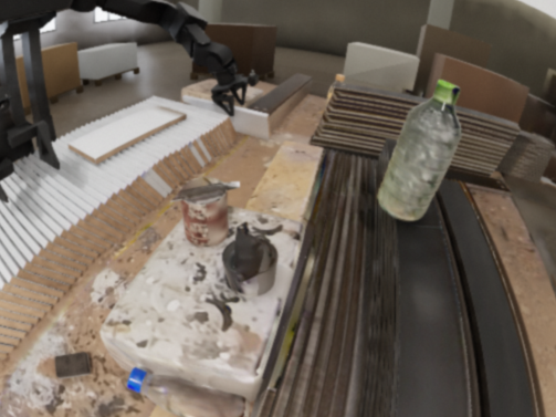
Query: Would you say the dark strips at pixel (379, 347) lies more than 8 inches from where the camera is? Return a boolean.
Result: true
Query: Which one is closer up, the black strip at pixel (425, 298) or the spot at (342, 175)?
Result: Pretty sure it's the black strip at pixel (425, 298).
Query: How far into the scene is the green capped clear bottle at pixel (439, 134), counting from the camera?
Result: I'd say 11.7 inches.
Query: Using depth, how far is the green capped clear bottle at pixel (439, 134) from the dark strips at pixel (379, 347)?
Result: 10.1 inches or so.
